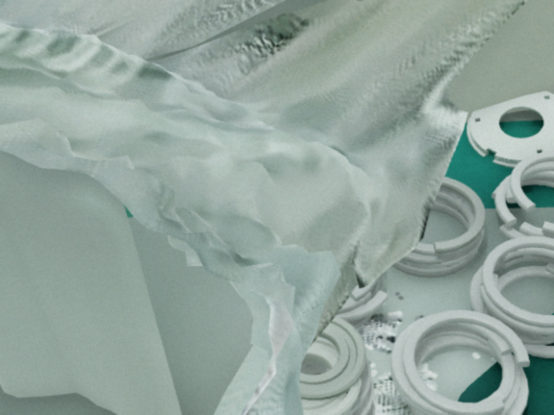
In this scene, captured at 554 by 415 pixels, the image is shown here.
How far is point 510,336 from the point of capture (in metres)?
0.333

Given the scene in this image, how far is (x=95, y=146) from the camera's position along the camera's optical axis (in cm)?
28.7

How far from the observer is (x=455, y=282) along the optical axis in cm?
37.9

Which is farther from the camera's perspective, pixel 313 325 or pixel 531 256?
pixel 531 256

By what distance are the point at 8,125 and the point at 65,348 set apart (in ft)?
0.340

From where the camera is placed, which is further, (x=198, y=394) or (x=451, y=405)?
(x=198, y=394)

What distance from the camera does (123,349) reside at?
0.302 metres

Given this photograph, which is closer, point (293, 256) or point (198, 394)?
point (293, 256)

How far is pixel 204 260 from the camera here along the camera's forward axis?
0.224 meters

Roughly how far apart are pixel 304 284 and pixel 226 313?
13.6 cm

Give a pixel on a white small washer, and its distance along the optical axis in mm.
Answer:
[346, 365], 320 mm

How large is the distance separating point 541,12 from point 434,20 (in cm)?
7.0

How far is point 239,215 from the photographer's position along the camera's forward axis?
10.72 inches

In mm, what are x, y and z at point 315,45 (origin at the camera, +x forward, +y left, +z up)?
(391, -18, 75)

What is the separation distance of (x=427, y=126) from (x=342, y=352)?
0.351ft

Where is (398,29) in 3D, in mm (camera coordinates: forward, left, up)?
(383, -55, 80)

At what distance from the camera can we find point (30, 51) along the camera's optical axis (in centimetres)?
32.1

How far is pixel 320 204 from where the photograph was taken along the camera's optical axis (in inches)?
12.08
